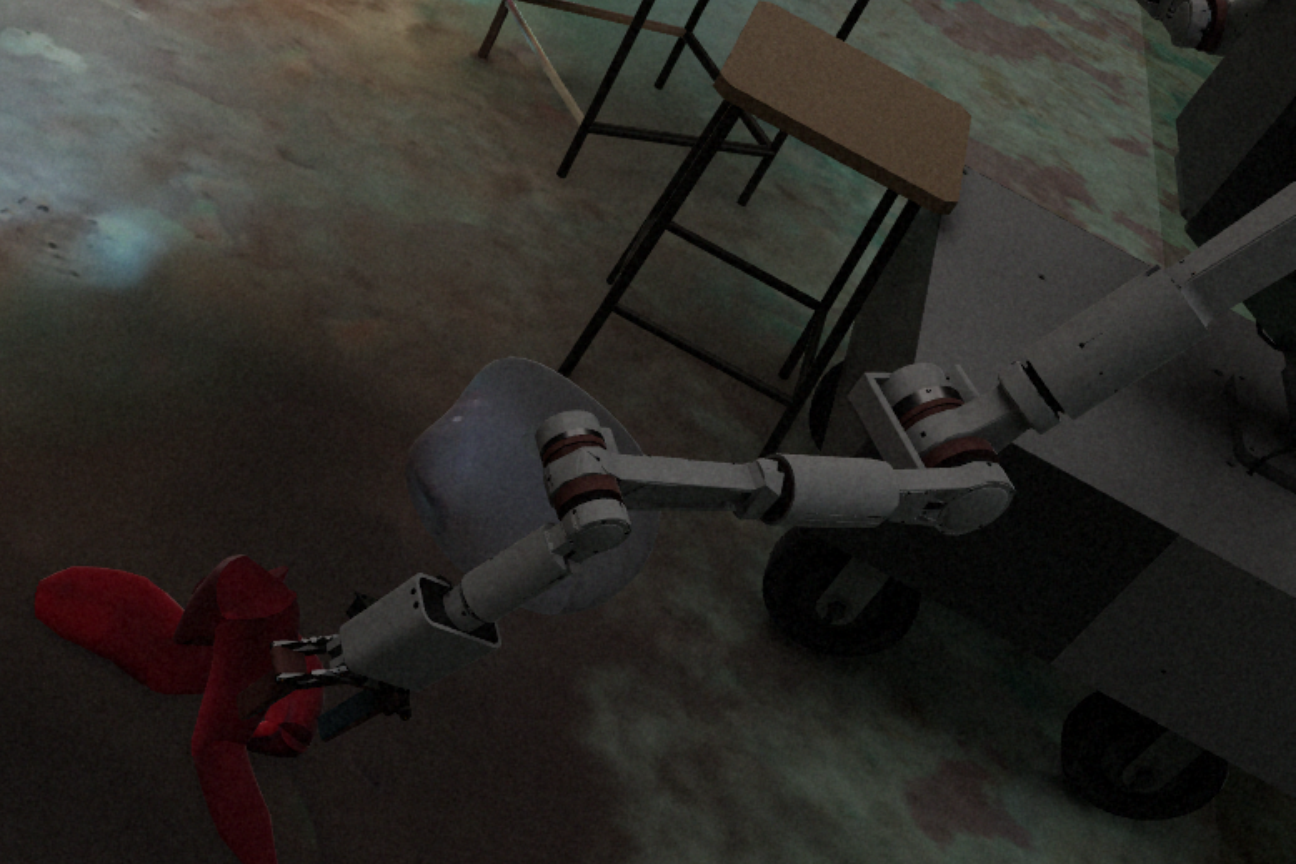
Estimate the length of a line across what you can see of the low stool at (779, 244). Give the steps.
Actual size ≈ 41.1 cm
Endpoints: (713, 367), (879, 61)
Size in pixels = √((879 − 713)² + (367 − 61)²) = 348 px
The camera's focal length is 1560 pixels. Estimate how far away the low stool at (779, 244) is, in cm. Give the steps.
Depth = focal length × actual size / size in pixels = 1560 × 41.1 / 348 = 184.2 cm
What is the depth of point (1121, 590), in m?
1.476
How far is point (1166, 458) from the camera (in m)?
1.520
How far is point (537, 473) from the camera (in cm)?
158.9
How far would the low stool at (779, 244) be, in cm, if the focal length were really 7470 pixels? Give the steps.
Depth = focal length × actual size / size in pixels = 7470 × 41.1 / 348 = 882.2 cm
